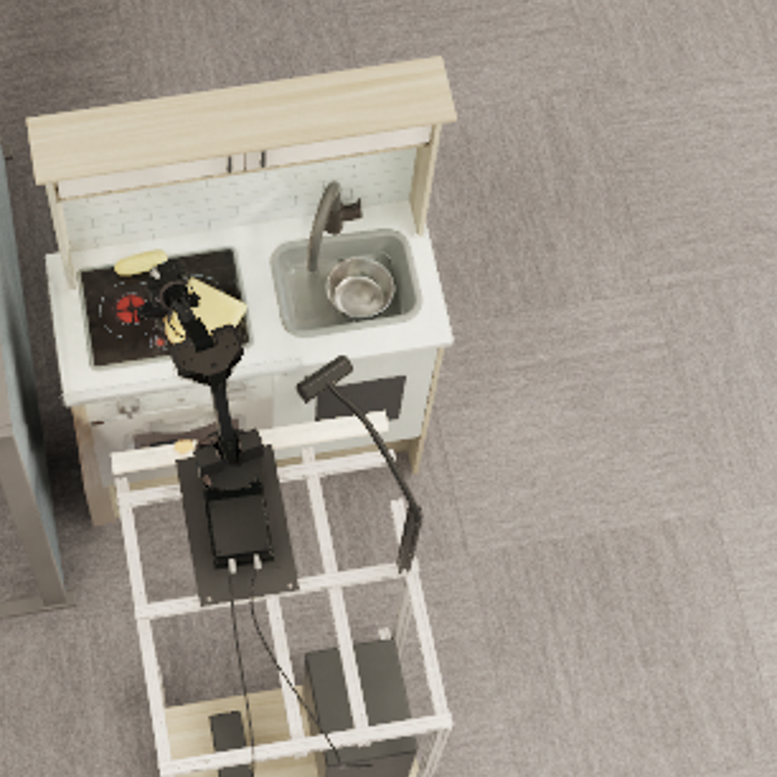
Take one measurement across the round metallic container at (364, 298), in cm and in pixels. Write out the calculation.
True size: about 11.7 cm
Edges: (335, 264), (383, 312)
Size in pixels = sqrt((383 - 335)^2 + (312 - 264)^2) = 68 px
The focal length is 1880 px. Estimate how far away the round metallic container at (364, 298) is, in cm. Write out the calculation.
Depth = focal length * true size / size in pixels = 1880 * 11.7 / 68 = 323.5 cm
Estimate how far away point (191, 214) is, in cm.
318.7
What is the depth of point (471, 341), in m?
3.87
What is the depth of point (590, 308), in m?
3.90
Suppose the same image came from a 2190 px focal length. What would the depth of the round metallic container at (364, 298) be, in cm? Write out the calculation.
Depth = focal length * true size / size in pixels = 2190 * 11.7 / 68 = 376.8 cm
